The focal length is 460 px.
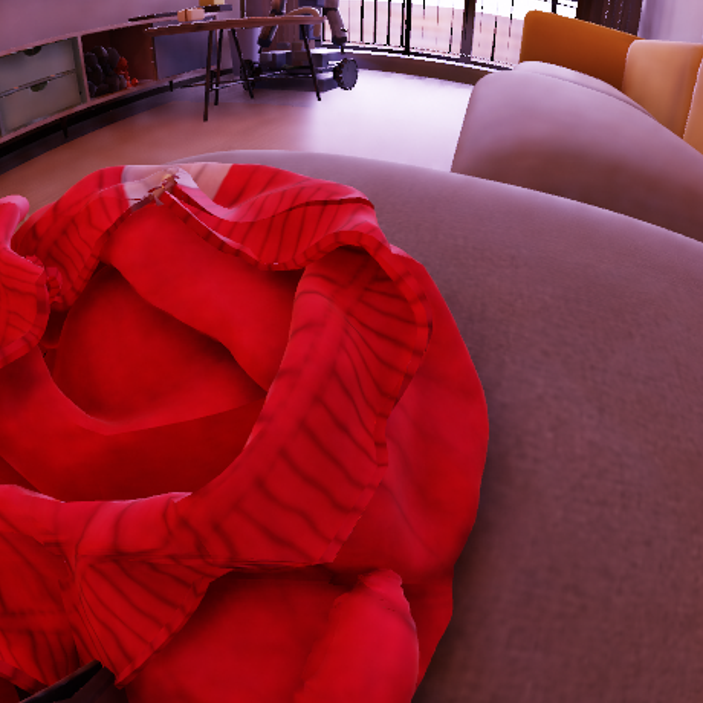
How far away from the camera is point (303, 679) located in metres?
0.04

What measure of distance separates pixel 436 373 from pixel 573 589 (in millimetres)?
51

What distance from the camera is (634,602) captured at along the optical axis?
6.9 cm

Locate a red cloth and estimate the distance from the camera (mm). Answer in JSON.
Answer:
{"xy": [272, 393], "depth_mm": 49}

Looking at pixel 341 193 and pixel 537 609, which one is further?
pixel 341 193

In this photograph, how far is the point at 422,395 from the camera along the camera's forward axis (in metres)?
0.08

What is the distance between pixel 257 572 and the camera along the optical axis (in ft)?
0.18

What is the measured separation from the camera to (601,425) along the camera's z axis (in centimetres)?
10.1

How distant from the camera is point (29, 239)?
0.08 m

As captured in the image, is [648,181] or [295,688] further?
[648,181]

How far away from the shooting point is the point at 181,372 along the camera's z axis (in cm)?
8.1

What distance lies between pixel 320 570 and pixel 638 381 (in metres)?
0.10

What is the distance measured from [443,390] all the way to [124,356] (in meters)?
0.06

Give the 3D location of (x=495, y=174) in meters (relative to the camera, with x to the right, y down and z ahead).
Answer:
(0.154, -0.183, 0.439)

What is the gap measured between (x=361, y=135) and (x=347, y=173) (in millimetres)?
1506

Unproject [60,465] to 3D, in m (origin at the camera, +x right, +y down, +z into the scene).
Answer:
(-0.049, 0.020, 0.065)

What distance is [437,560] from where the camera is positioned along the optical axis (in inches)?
2.72

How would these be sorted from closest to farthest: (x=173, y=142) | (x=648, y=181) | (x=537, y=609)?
(x=537, y=609) < (x=648, y=181) < (x=173, y=142)
